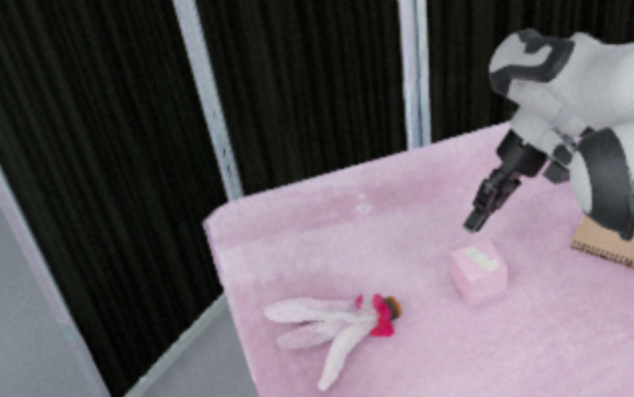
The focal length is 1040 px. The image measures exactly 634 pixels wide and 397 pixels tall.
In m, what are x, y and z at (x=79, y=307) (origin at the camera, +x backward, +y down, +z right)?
(-2.152, 0.222, -0.482)

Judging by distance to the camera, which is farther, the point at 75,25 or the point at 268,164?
the point at 268,164

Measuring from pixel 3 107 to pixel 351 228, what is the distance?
2.037 feet

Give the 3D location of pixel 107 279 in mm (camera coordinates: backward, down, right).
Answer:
(-2191, 168, -433)

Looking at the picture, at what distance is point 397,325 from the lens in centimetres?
169.9

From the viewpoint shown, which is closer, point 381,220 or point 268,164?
point 381,220

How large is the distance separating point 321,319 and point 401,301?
13.9cm

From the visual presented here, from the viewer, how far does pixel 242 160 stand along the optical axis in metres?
2.38

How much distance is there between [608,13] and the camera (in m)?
2.15

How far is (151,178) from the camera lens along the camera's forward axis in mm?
2173

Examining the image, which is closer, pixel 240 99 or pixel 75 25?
pixel 75 25

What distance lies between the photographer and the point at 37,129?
186.3 cm

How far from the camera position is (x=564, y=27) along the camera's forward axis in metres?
2.19

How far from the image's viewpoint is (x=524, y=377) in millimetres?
1601

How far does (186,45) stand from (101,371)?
0.75 metres

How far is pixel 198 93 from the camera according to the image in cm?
218.0

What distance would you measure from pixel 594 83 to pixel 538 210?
69.2 cm
